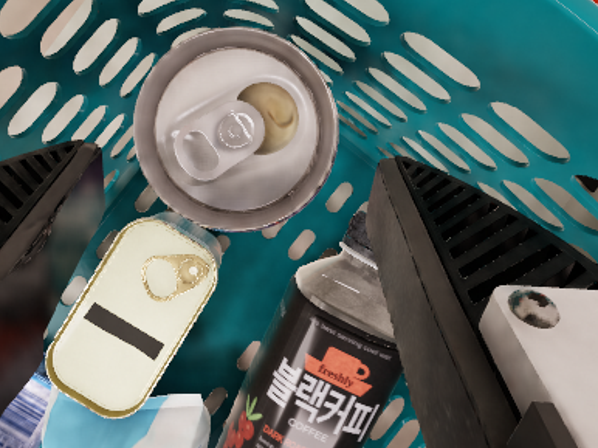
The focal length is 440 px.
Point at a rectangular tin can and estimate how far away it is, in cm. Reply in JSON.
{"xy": [85, 349], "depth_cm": 22.2}
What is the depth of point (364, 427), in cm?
20.8
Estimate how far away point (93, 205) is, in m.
0.120
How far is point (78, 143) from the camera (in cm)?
12.1
